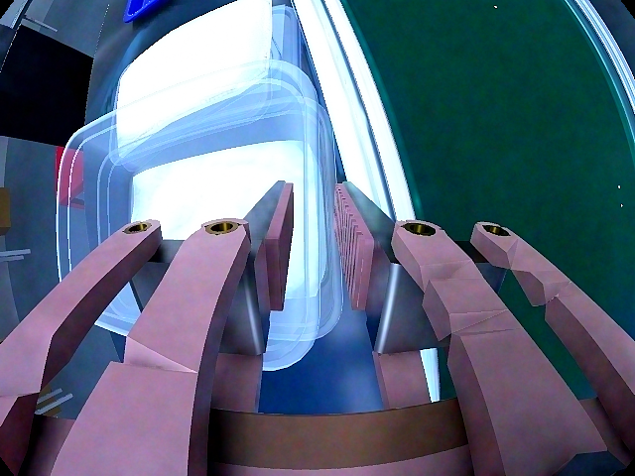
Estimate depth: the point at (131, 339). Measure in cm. About 1.9 cm from the camera.
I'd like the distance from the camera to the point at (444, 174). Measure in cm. The depth is 17.8 cm.
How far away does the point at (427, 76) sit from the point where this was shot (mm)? Approximately 175 mm.
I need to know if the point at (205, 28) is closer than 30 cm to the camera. Yes
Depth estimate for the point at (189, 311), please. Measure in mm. Roughly 24 mm.
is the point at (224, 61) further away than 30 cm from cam No
